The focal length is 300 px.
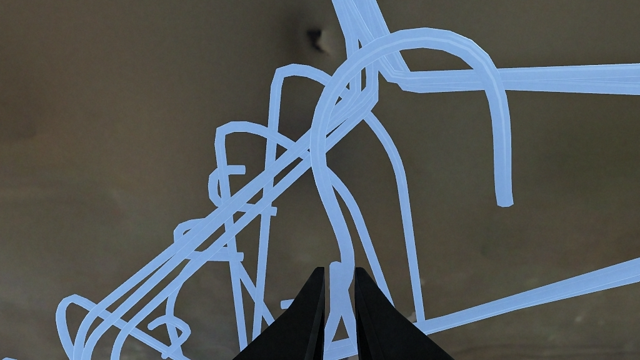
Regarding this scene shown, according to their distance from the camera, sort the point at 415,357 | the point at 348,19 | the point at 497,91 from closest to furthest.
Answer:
the point at 415,357
the point at 497,91
the point at 348,19

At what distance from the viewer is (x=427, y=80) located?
0.11 meters

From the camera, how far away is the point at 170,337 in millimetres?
192

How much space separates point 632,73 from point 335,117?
0.11 meters

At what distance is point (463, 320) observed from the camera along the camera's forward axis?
15.1 cm

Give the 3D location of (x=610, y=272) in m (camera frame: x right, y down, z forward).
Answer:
(0.138, 0.044, 0.143)

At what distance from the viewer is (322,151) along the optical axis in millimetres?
87

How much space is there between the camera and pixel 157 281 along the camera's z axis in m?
0.14

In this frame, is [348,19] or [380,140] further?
[380,140]

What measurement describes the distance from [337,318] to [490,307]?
0.09m

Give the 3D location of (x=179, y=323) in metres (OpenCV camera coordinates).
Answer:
(-0.085, 0.087, 0.183)

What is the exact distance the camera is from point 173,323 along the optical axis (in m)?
0.18

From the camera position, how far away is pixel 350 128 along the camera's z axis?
126mm

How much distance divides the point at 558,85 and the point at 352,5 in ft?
0.28

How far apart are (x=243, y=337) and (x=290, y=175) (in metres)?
0.11

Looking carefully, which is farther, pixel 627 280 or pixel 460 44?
pixel 627 280

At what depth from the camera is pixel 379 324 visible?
70 mm
